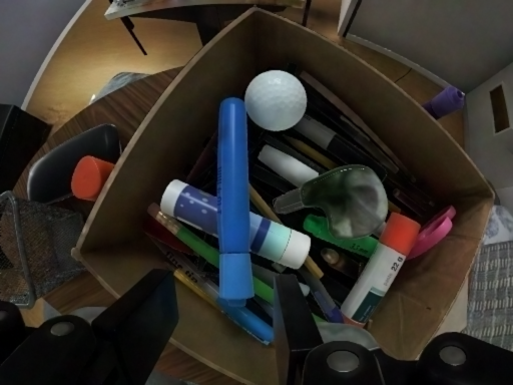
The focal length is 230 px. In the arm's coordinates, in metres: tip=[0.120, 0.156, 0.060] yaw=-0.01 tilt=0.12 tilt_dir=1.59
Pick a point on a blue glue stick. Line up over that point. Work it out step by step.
Blue glue stick: at (199, 208)
Spot straight below the gripper: (233, 272)
Gap right in the picture ≈ -0.022 m
Gap up in the picture ≈ 0.032 m
Picture right, in the arm's axes = (cos(yaw), sin(yaw)) = (cos(-0.01), sin(-0.01)) = (1.000, -0.010)
Picture up, in the arm's axes = (-sin(yaw), cos(yaw)) = (0.010, 1.000)
Move = gap right * picture right + gap up * picture up = -0.022 * (1.000, -0.010) + 0.032 * (0.010, 1.000) = (-0.022, 0.032) m
New position = tip + move = (0.120, 0.156) + (-0.022, 0.032) = (0.098, 0.188) m
Distance to move = sqrt((-0.022)^2 + 0.032^2) = 0.039 m
Lined up to begin with (within 0.02 m)? 0.039 >= 0.02, so no
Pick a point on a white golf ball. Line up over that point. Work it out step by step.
White golf ball: at (285, 97)
Spot straight below the gripper: (233, 272)
Gap right in the picture ≈ 0.028 m
Gap up in the picture ≈ 0.097 m
Picture right, in the arm's axes = (cos(yaw), sin(yaw)) = (cos(-0.01), sin(-0.01)) = (1.000, -0.010)
Picture up, in the arm's axes = (-sin(yaw), cos(yaw)) = (0.010, 1.000)
Move = gap right * picture right + gap up * picture up = 0.028 * (1.000, -0.010) + 0.097 * (0.010, 1.000) = (0.029, 0.097) m
New position = tip + move = (0.120, 0.156) + (0.029, 0.097) = (0.149, 0.253) m
Distance to move = sqrt(0.029^2 + 0.097^2) = 0.101 m
Lined up to begin with (within 0.02 m)? 0.101 >= 0.02, so no
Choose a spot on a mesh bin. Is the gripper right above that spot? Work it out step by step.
Mesh bin: at (15, 202)
Spot straight below the gripper: (233, 272)
Gap right in the picture ≈ -0.179 m
Gap up in the picture ≈ 0.032 m
Picture right, in the arm's axes = (cos(yaw), sin(yaw)) = (cos(-0.01), sin(-0.01)) = (1.000, -0.010)
Picture up, in the arm's axes = (-sin(yaw), cos(yaw)) = (0.010, 1.000)
Move = gap right * picture right + gap up * picture up = -0.179 * (1.000, -0.010) + 0.032 * (0.010, 1.000) = (-0.179, 0.034) m
New position = tip + move = (0.120, 0.156) + (-0.179, 0.034) = (-0.059, 0.190) m
Distance to move = sqrt((-0.179)^2 + 0.034^2) = 0.182 m
Lined up (within 0.02 m)? 0.182 >= 0.02, so no
